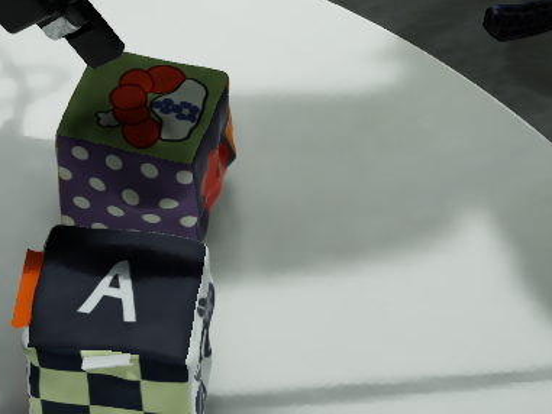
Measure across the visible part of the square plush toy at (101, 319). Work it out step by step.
Real span ≈ 9.6 cm
Endpoints: (13, 319), (211, 319)
Span in pixels = 211 − 13 = 198 px
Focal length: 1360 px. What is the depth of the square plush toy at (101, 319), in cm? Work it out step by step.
Distance = focal length × real span / span in pixels = 1360 × 9.6 / 198 = 65.9 cm
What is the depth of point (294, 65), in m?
0.86
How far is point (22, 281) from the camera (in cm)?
62.9
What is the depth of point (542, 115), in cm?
192.5
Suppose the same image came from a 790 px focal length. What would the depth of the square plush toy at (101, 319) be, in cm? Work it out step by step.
Distance = focal length × real span / span in pixels = 790 × 9.6 / 198 = 38.3 cm
